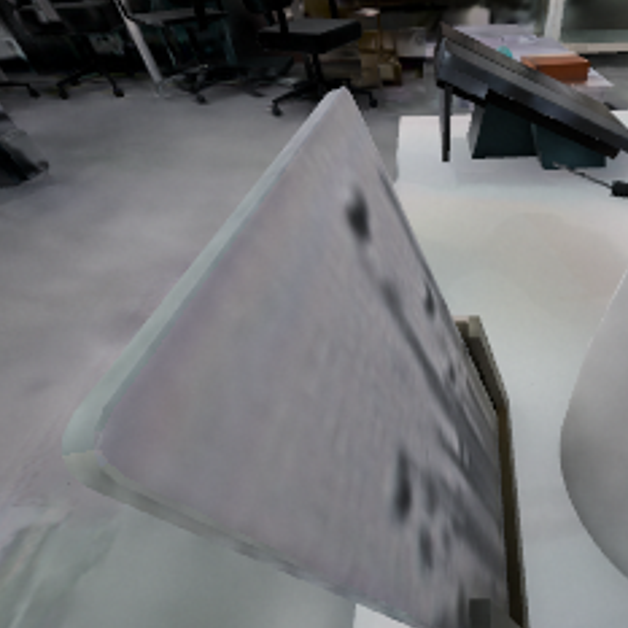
How much more distant than the spot at (x=351, y=610) is the spot at (x=128, y=570)? (Unit: millimetres) Digits only.
Answer:
216
Compute the depth of the spot at (x=375, y=281) in camera coordinates. (Unit: millimetres) Digits only.
Answer:
79
Which would the camera see as farther away: the spot at (x=195, y=561) or the desk telephone at (x=491, y=119)?
Answer:
spot at (x=195, y=561)
i need the depth for the spot at (x=327, y=526)
(Unit: millimetres) Digits only.
Answer:
52
